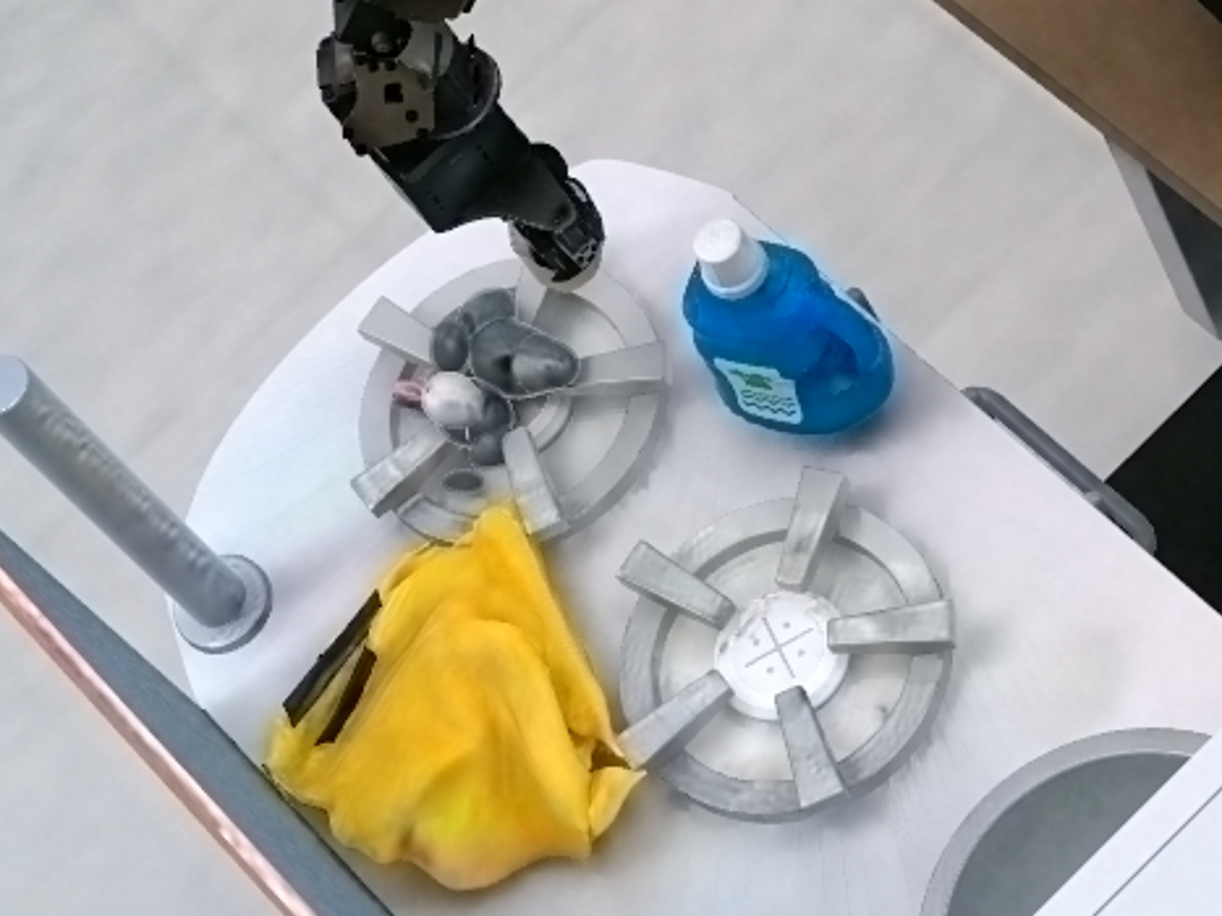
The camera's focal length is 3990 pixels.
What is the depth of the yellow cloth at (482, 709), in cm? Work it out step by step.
True size ~ 12.6 cm
Edge pixels: (296, 799), (591, 658)
Size in the image = sqrt((591 - 296)**2 + (799 - 658)**2) = 327 px
Distance = focal length * true size / size in the image = 3990 * 12.6 / 327 = 153.7 cm
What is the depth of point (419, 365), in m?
1.61
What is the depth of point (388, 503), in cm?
157.8
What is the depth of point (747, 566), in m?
1.53
